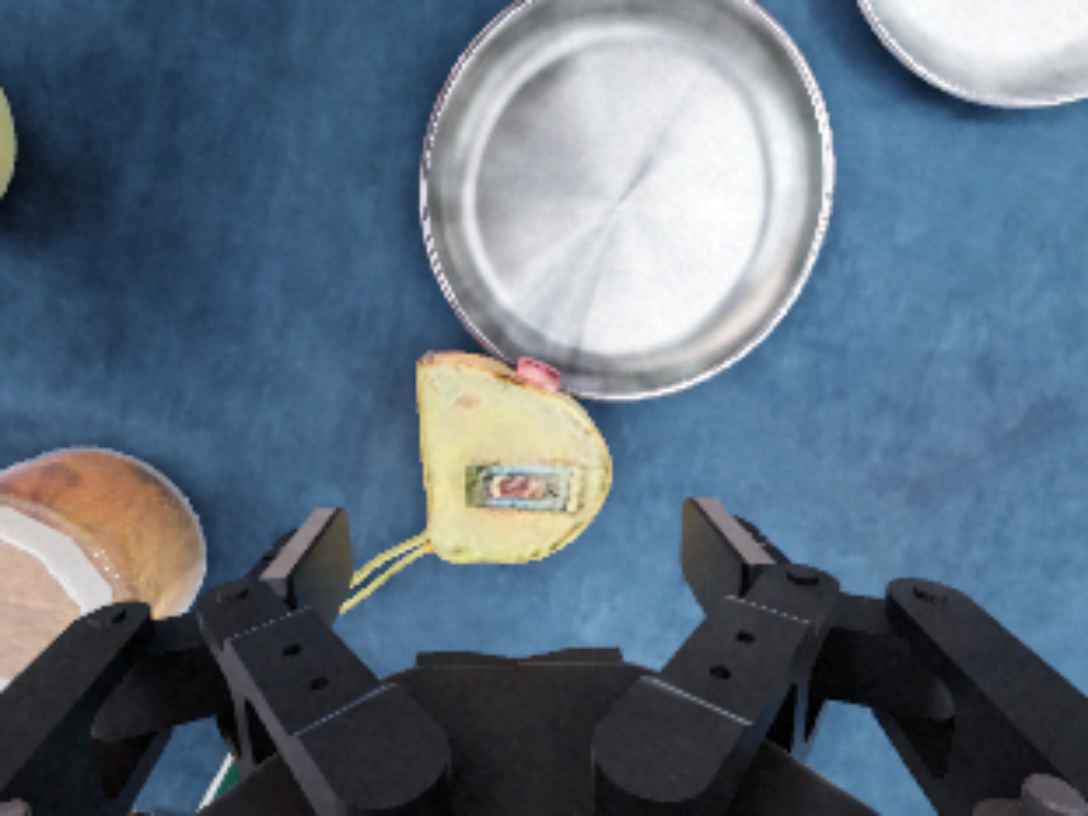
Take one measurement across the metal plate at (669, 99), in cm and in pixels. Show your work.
Actual size ≈ 13.8 cm
Edge pixels: (420, 182), (832, 182)
Size in the image = 832 - 420 = 412 px
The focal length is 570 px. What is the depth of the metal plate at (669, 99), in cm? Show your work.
Distance = focal length * actual size / size in the image = 570 * 13.8 / 412 = 19.1 cm
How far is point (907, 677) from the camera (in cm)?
9.3
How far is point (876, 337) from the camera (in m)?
0.216
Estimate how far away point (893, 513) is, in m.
0.232
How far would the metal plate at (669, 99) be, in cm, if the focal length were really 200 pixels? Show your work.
Distance = focal length * actual size / size in the image = 200 * 13.8 / 412 = 6.7 cm
